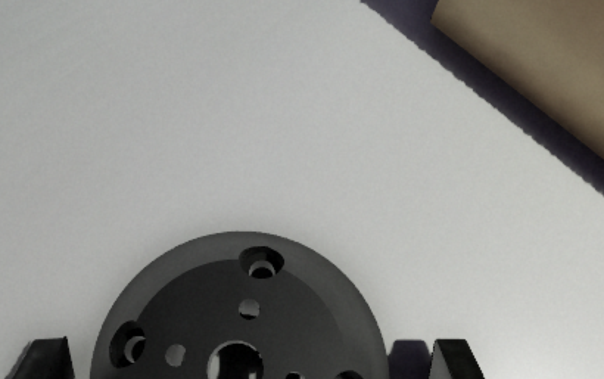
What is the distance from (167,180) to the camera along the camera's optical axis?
0.154 meters

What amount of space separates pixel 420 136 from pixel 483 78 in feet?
0.091

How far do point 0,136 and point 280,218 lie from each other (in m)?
0.083

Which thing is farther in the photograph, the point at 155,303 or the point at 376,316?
the point at 376,316

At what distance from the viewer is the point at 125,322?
12.2cm

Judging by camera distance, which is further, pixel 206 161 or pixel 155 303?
pixel 206 161

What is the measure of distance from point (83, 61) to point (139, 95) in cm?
2.1

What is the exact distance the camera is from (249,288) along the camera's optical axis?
0.120m

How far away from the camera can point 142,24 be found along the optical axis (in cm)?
17.2

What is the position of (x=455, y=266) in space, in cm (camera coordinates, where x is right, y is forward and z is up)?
(4.1, 15.1, -2.0)

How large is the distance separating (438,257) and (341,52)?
2.65 inches

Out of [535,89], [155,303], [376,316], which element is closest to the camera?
[155,303]

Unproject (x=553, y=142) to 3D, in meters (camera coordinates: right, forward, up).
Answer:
(0.071, 0.166, 0.013)

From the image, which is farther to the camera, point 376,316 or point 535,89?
point 535,89

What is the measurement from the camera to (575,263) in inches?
6.04

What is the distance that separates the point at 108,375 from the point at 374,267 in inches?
2.82

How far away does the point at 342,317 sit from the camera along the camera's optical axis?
0.406 feet

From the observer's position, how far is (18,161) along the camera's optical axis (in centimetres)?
15.4

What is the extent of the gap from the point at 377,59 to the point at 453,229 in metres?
0.056

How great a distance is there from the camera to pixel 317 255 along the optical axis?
5.75 inches

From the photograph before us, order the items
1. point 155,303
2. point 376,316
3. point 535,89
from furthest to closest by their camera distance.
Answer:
point 535,89, point 376,316, point 155,303

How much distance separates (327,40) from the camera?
174 millimetres

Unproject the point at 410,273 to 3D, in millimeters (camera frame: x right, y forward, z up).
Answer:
(28, 149, -22)
